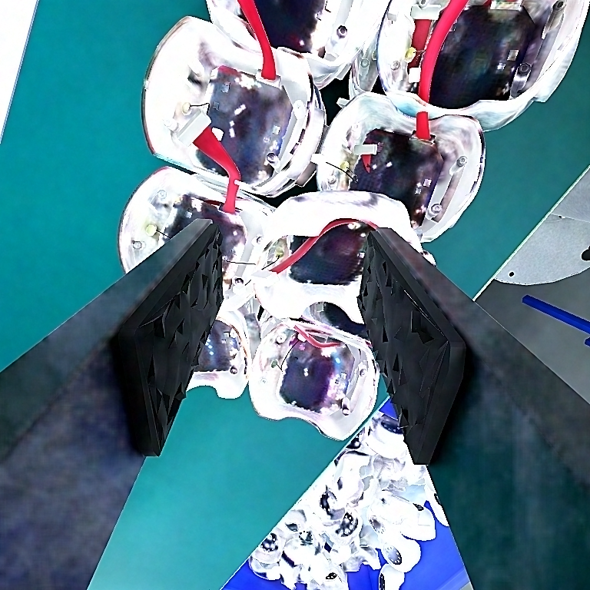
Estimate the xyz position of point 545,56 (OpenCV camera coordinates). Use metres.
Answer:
(0.118, -0.112, 0.160)

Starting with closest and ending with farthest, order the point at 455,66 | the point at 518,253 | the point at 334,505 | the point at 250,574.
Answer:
the point at 455,66 → the point at 334,505 → the point at 250,574 → the point at 518,253

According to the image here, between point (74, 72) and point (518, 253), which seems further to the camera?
point (518, 253)

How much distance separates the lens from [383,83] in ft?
0.56

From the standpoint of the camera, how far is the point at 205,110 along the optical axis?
19.0 cm

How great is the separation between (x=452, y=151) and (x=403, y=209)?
70 millimetres

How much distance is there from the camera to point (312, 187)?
0.911 feet

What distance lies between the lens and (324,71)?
16.9cm

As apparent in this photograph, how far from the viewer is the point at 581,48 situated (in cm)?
24.5

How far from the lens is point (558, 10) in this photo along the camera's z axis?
5.82 inches

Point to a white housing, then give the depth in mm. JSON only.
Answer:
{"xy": [293, 352], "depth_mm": 251}

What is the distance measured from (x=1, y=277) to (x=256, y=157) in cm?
27.1

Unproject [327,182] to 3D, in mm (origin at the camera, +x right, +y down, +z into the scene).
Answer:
(20, -67, 204)

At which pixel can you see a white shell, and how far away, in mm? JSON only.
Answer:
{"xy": [293, 548], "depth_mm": 653}

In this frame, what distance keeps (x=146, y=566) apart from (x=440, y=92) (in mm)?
620

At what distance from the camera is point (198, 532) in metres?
0.44

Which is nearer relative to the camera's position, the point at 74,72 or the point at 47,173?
the point at 74,72

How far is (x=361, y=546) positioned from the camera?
2.456 ft

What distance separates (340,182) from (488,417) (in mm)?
202
